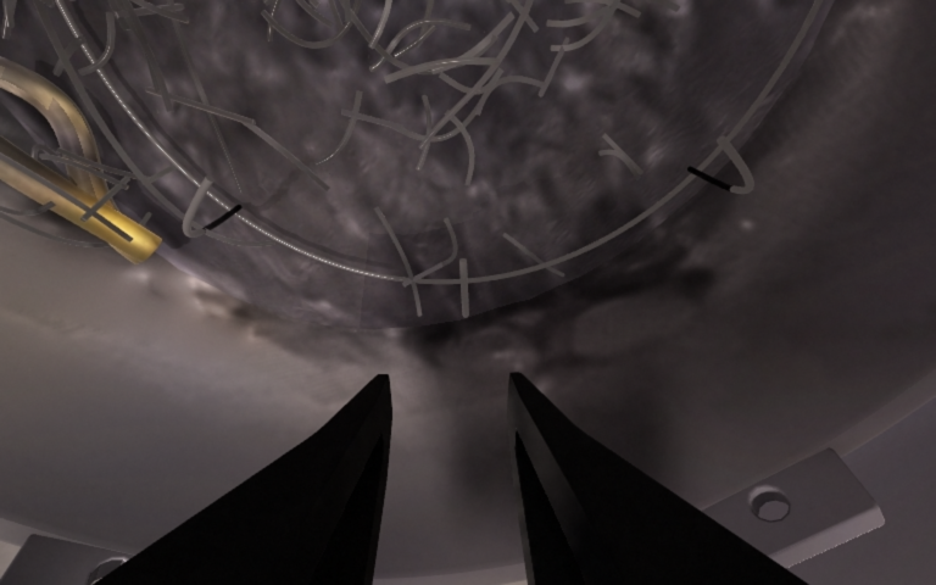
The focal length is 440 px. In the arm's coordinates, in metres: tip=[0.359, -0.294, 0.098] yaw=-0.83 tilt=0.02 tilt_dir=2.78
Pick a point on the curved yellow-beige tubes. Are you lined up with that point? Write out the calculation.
Curved yellow-beige tubes: at (48, 94)
Going straight down, the gripper lands at: (454, 246)
Gap right in the image ~ -0.132 m
Gap up in the image ~ 0.063 m
Image right, in the arm's axes = (cos(yaw), sin(yaw)) = (cos(-0.83), sin(-0.83)) = (0.675, -0.738)
Image up, in the arm's axes = (-sin(yaw), cos(yaw)) = (0.738, 0.675)
Move = gap right * image right + gap up * image up = -0.132 * (0.675, -0.738) + 0.063 * (0.738, 0.675) = (-0.043, 0.140) m
Target = tip + move = (0.359, -0.294) + (-0.043, 0.140) = (0.316, -0.154) m
Length of the move = sqrt((-0.043)**2 + 0.140**2) = 0.146 m
Lined up (within 0.02 m)? 0.146 >= 0.02, so no
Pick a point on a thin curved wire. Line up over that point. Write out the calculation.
Thin curved wire: at (746, 173)
Going straight down, the gripper lands at: (454, 246)
Gap right in the image ~ 0.078 m
Gap up in the image ~ 0.049 m
Image right, in the arm's axes = (cos(yaw), sin(yaw)) = (cos(-0.83), sin(-0.83)) = (0.675, -0.738)
Image up, in the arm's axes = (-sin(yaw), cos(yaw)) = (0.738, 0.675)
Move = gap right * image right + gap up * image up = 0.078 * (0.675, -0.738) + 0.049 * (0.738, 0.675) = (0.089, -0.024) m
Target = tip + move = (0.359, -0.294) + (0.089, -0.024) = (0.448, -0.318) m
Length of the move = sqrt(0.089**2 + (-0.024)**2) = 0.092 m
Lined up before the move (within 0.02 m)? 0.092 >= 0.02, so no
